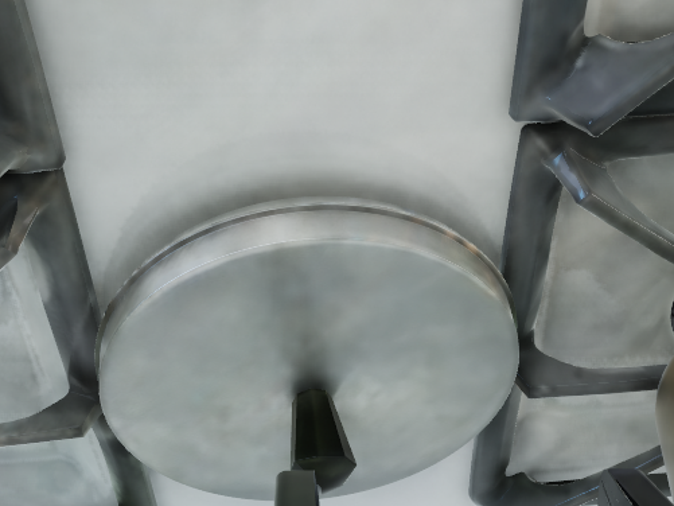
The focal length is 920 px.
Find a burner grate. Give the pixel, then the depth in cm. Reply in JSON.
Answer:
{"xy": [604, 71], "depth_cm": 26.9}

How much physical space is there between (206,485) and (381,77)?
18.5 cm

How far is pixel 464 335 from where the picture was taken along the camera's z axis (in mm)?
324

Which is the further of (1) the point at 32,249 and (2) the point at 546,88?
(1) the point at 32,249

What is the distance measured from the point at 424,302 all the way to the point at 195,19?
0.12m

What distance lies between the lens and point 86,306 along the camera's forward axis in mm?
328

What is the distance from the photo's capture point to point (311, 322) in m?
0.31

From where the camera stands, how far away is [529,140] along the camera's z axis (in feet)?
0.97

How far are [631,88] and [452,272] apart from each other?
7.9 centimetres

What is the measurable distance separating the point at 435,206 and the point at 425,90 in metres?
0.05

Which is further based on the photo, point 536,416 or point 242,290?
point 536,416

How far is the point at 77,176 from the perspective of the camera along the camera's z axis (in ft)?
0.96

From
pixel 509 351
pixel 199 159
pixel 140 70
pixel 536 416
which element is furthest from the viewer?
pixel 536 416

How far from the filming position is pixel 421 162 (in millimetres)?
302

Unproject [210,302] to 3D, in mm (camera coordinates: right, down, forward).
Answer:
(-41, 16, 296)

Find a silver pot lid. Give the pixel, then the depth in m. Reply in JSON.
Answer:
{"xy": [225, 361], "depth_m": 0.316}

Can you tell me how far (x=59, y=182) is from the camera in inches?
11.43

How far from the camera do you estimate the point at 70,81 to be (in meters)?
0.27

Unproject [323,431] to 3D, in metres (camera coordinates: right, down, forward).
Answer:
(-0.005, 0.061, 0.311)
